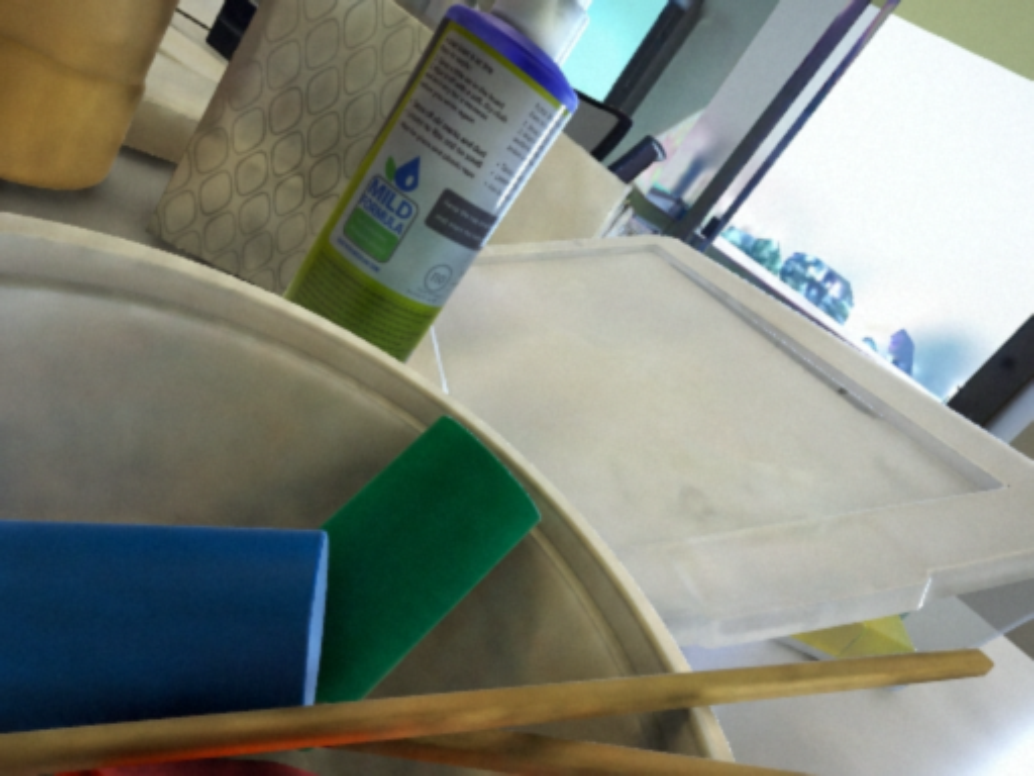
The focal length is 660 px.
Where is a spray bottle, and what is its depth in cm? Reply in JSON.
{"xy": [390, 255], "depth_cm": 21.1}
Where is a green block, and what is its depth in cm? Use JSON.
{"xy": [410, 520], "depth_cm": 11.8}
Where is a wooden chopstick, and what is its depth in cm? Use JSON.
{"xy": [247, 738], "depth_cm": 7.8}
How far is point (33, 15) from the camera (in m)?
0.209
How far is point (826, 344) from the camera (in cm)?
29.6
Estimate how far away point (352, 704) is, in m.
0.086
